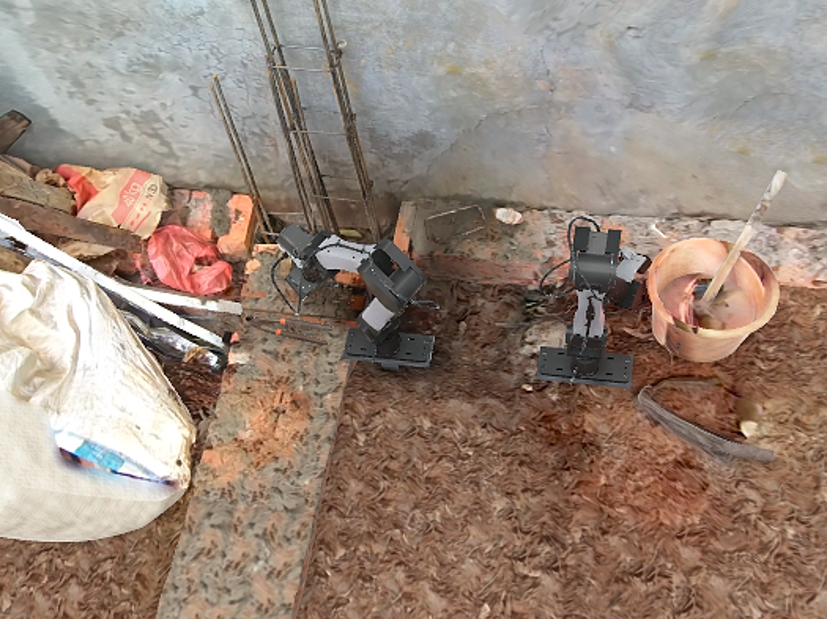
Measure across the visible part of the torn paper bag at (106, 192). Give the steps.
Actual size ≈ 28.3 cm
Edges: (63, 178), (162, 211)
Apparent size = √((162 − 63)² + (211 − 178)²) = 104 px
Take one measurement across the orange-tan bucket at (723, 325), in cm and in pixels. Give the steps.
Actual size ≈ 26.8 cm
Edges: (650, 300), (778, 300)
Apparent size = 778 − 650 = 128 px
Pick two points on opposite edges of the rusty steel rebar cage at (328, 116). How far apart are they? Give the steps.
Actual size ≈ 15.5 cm
Edges: (288, 128), (352, 110)
Apparent size = √((352 − 288)² + (128 − 110)²) = 66 px
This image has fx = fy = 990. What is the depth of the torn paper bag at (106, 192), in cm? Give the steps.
Distance = focal length × actual size / apparent size = 990 × 28.3 / 104 = 269.4 cm
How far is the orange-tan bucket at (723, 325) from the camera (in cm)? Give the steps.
Distance = focal length × actual size / apparent size = 990 × 26.8 / 128 = 207.3 cm
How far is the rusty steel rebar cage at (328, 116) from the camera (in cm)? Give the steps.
Distance = focal length × actual size / apparent size = 990 × 15.5 / 66 = 232.5 cm
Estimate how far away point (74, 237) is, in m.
2.537
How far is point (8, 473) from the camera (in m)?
2.017
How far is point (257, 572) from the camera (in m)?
2.173
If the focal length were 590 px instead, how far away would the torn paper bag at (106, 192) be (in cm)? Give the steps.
Distance = focal length × actual size / apparent size = 590 × 28.3 / 104 = 160.5 cm
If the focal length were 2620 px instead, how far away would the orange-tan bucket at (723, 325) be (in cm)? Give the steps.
Distance = focal length × actual size / apparent size = 2620 × 26.8 / 128 = 548.6 cm
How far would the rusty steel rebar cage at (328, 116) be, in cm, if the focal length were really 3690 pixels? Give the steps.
Distance = focal length × actual size / apparent size = 3690 × 15.5 / 66 = 866.6 cm
